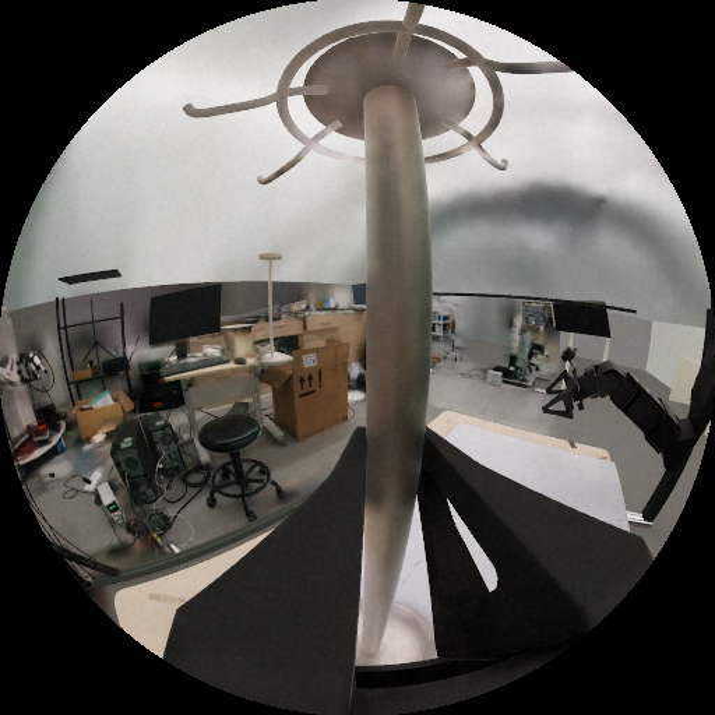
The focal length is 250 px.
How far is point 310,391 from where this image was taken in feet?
5.603

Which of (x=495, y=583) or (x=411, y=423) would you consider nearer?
(x=411, y=423)

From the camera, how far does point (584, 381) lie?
386 millimetres

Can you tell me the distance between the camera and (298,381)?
1.610 m

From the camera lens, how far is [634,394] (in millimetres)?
296

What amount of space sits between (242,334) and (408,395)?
1.546 metres

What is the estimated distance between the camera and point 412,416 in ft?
0.205

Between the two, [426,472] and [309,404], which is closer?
[426,472]

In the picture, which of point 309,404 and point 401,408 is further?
point 309,404

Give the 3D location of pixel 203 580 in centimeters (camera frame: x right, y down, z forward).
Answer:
(-22.3, 32.2, 20.3)

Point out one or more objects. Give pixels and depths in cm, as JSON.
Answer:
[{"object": "black computer", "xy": [129, 437], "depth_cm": 86.3}, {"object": "small computer", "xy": [152, 429], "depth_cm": 103.0}, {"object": "black stool", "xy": [225, 440], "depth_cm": 89.4}, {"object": "large carton", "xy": [305, 398], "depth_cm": 167.6}, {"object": "metal utensil stand", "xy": [356, 81], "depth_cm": 4.2}, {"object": "bucket", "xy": [233, 342], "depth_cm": 140.3}]

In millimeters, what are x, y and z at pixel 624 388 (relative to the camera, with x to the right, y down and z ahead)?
(575, 68, 304)

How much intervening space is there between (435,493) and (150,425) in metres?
1.636

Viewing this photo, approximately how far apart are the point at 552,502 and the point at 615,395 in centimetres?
60.9

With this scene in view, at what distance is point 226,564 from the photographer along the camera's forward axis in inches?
9.57

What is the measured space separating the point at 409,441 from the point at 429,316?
34 millimetres

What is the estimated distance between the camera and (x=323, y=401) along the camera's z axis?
5.956ft

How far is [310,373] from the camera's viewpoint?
1.685m
